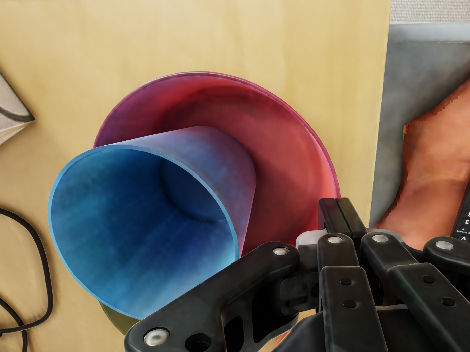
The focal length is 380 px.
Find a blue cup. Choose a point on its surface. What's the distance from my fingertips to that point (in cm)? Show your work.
Where the fingertips would meet: at (332, 218), depth ~ 17.1 cm
Blue cup: at (149, 248), depth ~ 19.6 cm
Forward = object depth - fingertip depth = 19.6 - 17.1 = 2.5 cm
Right of the fingertips ~ -8.9 cm
Down from the fingertips ~ 1.5 cm
Distance = sqrt(forward**2 + right**2 + down**2) = sqrt(2.5**2 + (-8.9)**2 + 1.5**2) = 9.4 cm
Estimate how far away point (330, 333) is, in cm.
8.0
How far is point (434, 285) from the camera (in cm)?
9.4
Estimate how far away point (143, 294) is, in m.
0.174
